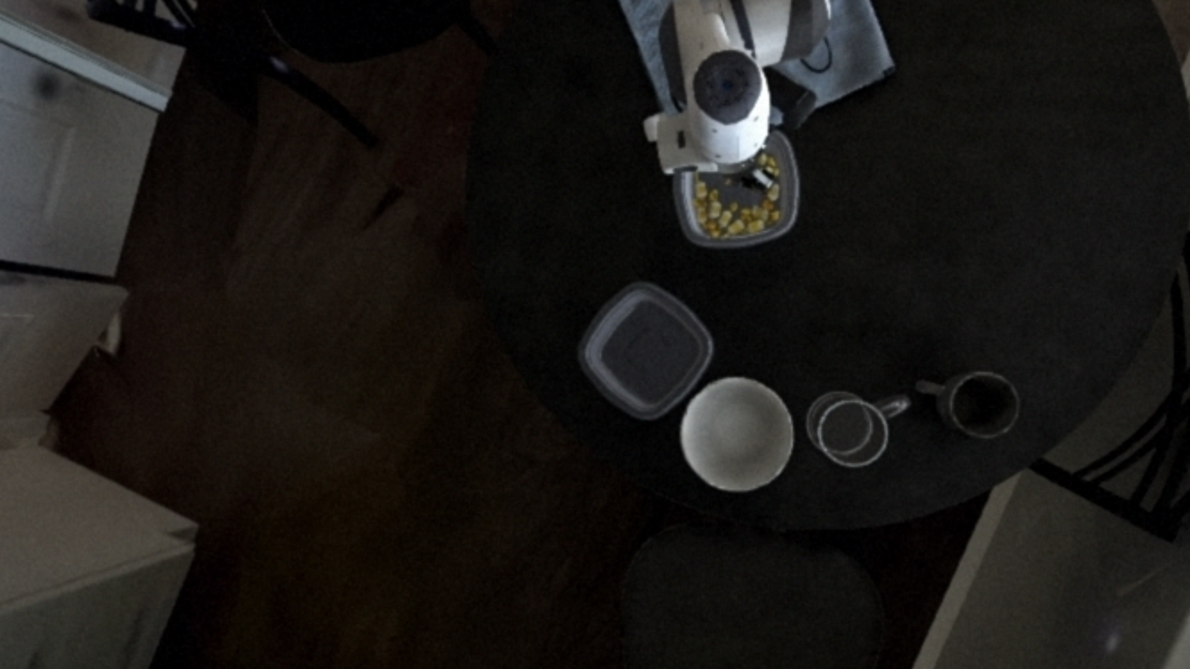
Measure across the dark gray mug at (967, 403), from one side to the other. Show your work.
True span ≈ 8.0 cm
Opposite edges: (967, 374), (967, 434)
Span in pixels = 434 − 374 = 60 px
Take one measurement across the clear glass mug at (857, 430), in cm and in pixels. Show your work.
True span ≈ 9.2 cm
Opposite edges: (855, 466), (859, 397)
Span in pixels = √((859 − 855)² + (466 − 397)²) = 69 px
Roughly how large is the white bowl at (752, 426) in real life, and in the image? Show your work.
True span ≈ 16.4 cm
Opposite edges: (736, 377), (736, 491)
Span in pixels = 491 − 377 = 114 px
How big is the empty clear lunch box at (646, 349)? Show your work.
True span ≈ 18.0 cm
Opposite edges: (603, 393), (688, 307)
Span in pixels = √((688 − 603)² + (393 − 307)²) = 121 px
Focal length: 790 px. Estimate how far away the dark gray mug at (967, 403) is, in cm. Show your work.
Distance = focal length × true span / span in pixels = 790 × 8.0 / 60 = 105.3 cm
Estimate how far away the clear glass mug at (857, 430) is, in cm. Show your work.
Distance = focal length × true span / span in pixels = 790 × 9.2 / 69 = 105.3 cm
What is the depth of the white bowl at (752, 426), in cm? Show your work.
Distance = focal length × true span / span in pixels = 790 × 16.4 / 114 = 113.6 cm
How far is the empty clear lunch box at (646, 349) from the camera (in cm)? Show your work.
Distance = focal length × true span / span in pixels = 790 × 18.0 / 121 = 117.5 cm
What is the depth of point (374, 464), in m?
2.109
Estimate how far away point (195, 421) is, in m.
2.204
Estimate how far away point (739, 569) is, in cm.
148.3
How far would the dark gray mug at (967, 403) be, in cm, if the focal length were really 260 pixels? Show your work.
Distance = focal length × true span / span in pixels = 260 × 8.0 / 60 = 34.7 cm
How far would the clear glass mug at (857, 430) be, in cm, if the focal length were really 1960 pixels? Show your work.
Distance = focal length × true span / span in pixels = 1960 × 9.2 / 69 = 261.3 cm
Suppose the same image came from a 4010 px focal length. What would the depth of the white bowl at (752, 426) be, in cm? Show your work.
Distance = focal length × true span / span in pixels = 4010 × 16.4 / 114 = 576.9 cm
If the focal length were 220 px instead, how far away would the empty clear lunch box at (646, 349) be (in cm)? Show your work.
Distance = focal length × true span / span in pixels = 220 × 18.0 / 121 = 32.7 cm
